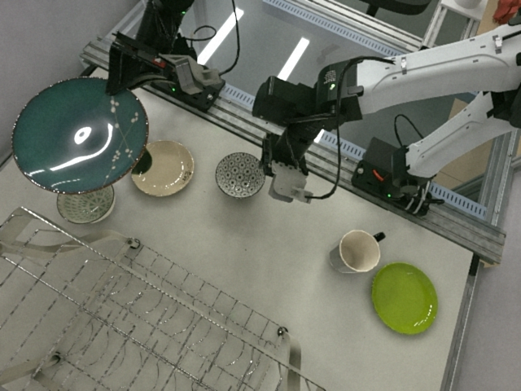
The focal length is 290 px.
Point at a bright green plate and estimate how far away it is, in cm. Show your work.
Position in the image: (412, 304)
Opposite edges: (404, 262), (404, 333)
Span in the image = 333 − 262 = 71 px
Physical span ≈ 15.3 cm
Depth = focal length × physical span / span in the image = 290 × 15.3 / 71 = 62.5 cm
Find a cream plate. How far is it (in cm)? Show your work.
Position in the image: (166, 164)
Opposite edges: (148, 193), (179, 143)
Span in the image = √((179 − 148)² + (193 − 143)²) = 59 px
Physical span ≈ 14.7 cm
Depth = focal length × physical span / span in the image = 290 × 14.7 / 59 = 72.3 cm
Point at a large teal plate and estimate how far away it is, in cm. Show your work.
Position in the image: (85, 156)
Opposite edges: (11, 135), (148, 135)
Span in the image = 148 − 11 = 137 px
Physical span ≈ 21.7 cm
Depth = focal length × physical span / span in the image = 290 × 21.7 / 137 = 45.9 cm
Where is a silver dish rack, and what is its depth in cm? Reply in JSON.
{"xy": [293, 382], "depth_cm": 39.3}
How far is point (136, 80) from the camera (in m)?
0.482
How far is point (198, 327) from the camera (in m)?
0.607
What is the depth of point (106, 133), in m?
0.501
